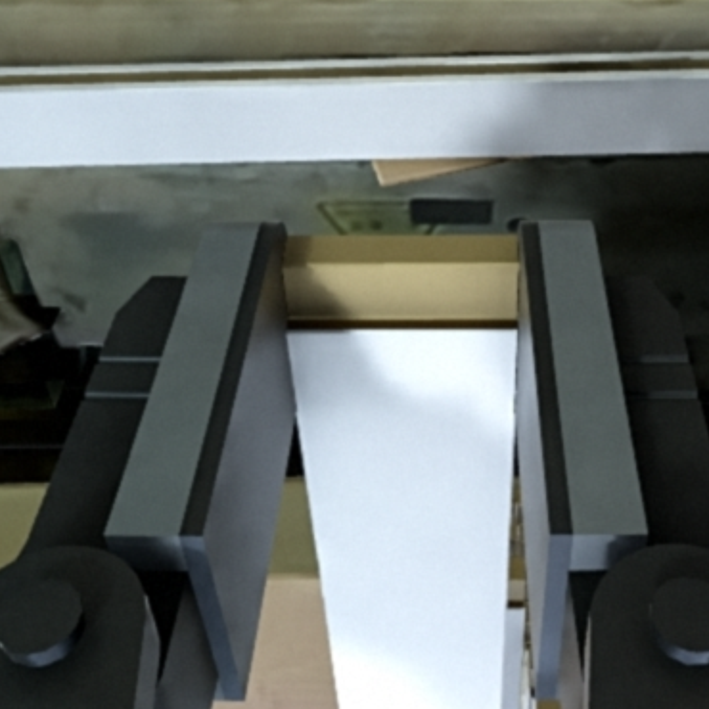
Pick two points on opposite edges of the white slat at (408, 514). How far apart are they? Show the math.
Real size ≈ 2.3 cm
Opposite edges: (310, 514), (511, 514)
Size in pixels = 511 − 310 = 201 px
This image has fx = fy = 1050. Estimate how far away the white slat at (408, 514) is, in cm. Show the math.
Depth = focal length × real size / size in pixels = 1050 × 2.3 / 201 = 12.0 cm
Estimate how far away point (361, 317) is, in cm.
10.2
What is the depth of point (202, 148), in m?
0.277
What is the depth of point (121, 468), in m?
0.080
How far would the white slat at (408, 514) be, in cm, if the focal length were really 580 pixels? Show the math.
Depth = focal length × real size / size in pixels = 580 × 2.3 / 201 = 6.6 cm
